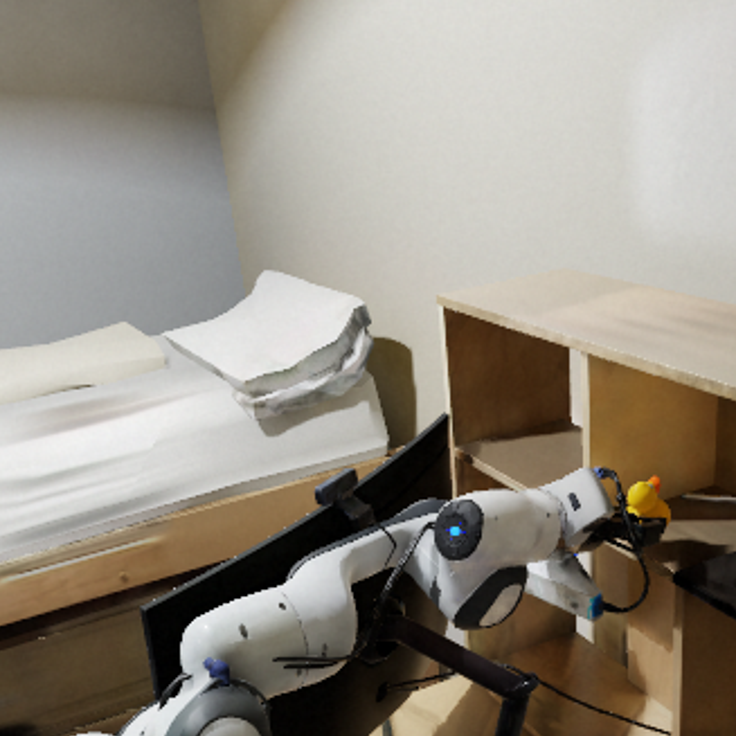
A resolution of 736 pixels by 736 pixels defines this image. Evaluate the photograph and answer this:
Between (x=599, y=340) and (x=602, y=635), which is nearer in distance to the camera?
(x=599, y=340)

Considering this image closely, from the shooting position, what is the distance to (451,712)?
179.0cm

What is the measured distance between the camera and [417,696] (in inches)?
72.83

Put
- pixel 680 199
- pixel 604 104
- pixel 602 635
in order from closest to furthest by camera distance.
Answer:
pixel 680 199
pixel 604 104
pixel 602 635

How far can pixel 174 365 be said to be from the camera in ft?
8.919

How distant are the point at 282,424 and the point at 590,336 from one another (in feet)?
4.010

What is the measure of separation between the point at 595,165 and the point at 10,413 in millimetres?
1536

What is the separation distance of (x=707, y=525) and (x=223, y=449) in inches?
51.58

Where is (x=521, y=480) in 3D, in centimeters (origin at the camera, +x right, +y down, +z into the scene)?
(24.9, 18.4, 159.5)

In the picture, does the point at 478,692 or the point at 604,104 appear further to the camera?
the point at 478,692

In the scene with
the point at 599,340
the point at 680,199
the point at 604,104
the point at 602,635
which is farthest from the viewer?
the point at 602,635

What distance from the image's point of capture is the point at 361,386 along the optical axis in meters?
2.537

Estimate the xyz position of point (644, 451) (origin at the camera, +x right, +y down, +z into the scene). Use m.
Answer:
(0.400, 0.122, 1.431)

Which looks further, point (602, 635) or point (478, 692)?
point (602, 635)

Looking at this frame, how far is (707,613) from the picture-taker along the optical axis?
127.8 cm

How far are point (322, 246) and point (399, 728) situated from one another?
165.1 centimetres

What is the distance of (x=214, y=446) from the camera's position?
2.380 m

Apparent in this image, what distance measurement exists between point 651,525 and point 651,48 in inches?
29.74

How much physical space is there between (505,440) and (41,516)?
3.618 ft

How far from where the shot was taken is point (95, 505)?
2259mm

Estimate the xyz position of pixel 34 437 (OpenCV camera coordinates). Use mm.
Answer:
(-777, 164, 2283)

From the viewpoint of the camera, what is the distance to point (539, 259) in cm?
195.2

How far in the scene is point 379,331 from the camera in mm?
2768
